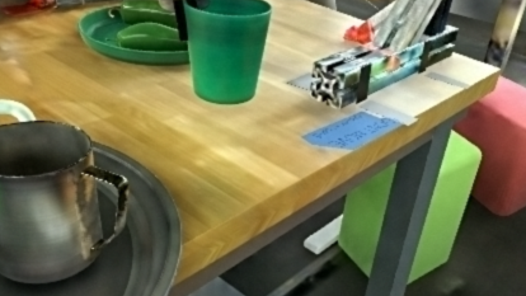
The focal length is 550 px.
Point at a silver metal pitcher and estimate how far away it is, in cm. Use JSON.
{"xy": [45, 163], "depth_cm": 36.3}
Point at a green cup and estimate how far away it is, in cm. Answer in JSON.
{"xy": [217, 80], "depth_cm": 47.2}
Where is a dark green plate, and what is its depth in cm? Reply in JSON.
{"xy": [93, 29], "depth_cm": 71.8}
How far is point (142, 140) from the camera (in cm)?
51.1
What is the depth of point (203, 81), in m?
0.478
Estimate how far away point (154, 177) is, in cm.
44.1
